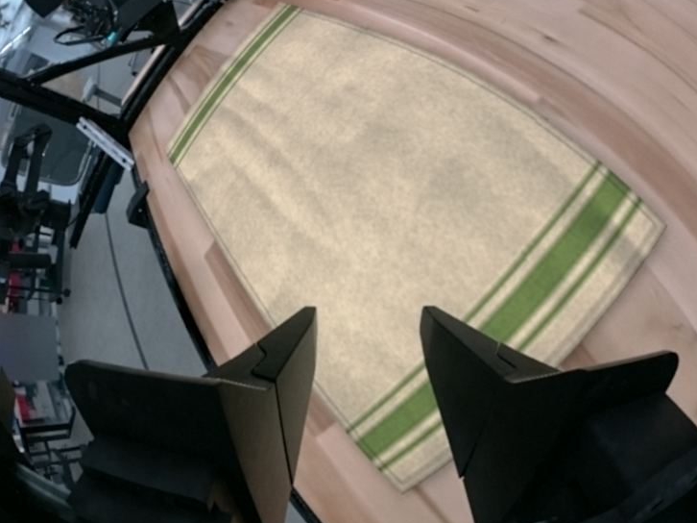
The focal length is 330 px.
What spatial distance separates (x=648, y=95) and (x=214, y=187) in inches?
16.12

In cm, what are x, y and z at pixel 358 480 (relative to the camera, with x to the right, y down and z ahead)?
(0.7, 16.9, 21.2)

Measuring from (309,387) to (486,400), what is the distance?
50 mm

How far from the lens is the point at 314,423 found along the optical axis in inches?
9.31

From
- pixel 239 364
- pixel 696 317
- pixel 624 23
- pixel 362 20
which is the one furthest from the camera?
pixel 362 20

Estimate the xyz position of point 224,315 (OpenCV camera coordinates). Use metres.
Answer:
(-0.120, 0.052, 0.296)

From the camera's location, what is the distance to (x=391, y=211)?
0.743 ft

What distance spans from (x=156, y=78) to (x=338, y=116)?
0.450m

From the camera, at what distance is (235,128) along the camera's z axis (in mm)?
322

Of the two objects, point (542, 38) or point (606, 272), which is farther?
point (542, 38)

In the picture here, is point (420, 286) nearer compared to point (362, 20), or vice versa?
point (420, 286)

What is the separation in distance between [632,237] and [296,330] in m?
0.204

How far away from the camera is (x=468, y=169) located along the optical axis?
20.4 cm

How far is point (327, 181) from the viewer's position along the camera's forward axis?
255mm

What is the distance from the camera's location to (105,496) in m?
0.031

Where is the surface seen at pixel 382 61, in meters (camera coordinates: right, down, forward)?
(0.029, -0.176, 0.248)

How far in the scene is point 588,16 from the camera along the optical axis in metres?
0.169

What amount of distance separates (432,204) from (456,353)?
15.2 cm

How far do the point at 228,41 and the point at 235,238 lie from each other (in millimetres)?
326

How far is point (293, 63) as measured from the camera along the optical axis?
299 millimetres

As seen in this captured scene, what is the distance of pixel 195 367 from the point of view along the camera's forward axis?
4.977ft

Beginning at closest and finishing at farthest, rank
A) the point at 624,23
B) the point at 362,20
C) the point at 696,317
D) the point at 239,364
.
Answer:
the point at 239,364, the point at 696,317, the point at 624,23, the point at 362,20

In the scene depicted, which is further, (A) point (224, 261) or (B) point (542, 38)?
(A) point (224, 261)
